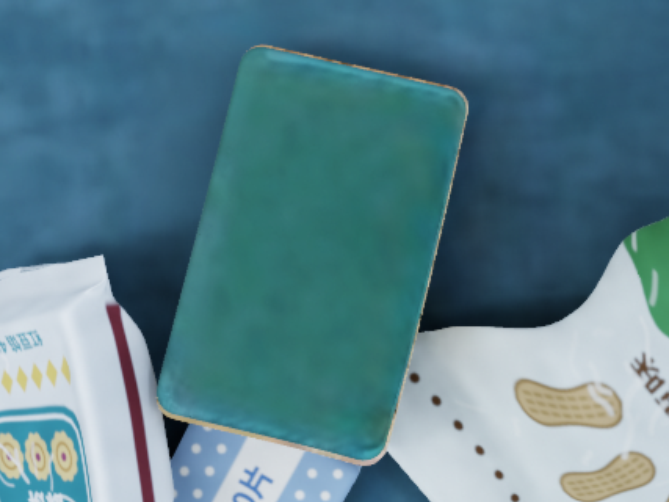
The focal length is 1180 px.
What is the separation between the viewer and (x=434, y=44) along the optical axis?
365mm

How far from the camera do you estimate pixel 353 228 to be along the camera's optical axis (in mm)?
331

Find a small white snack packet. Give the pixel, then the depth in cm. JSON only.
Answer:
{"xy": [91, 391], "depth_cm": 32.0}

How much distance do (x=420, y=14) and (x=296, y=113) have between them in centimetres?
5.8

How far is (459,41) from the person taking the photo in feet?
1.20

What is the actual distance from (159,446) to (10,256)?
0.309 feet

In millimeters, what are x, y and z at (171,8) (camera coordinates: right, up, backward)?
(-52, 76, -375)

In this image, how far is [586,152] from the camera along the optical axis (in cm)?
36.2

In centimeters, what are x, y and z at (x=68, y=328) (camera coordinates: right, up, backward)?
(-7.3, -2.1, -32.0)

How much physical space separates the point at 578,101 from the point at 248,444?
0.14 metres

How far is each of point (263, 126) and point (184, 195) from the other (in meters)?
0.05

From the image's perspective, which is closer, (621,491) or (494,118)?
(621,491)

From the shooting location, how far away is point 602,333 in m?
0.32

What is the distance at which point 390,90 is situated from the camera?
13.17 inches

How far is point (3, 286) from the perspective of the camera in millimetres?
365

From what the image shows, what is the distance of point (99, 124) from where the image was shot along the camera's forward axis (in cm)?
38.0

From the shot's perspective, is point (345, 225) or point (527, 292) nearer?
point (345, 225)

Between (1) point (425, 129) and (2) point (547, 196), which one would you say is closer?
(1) point (425, 129)
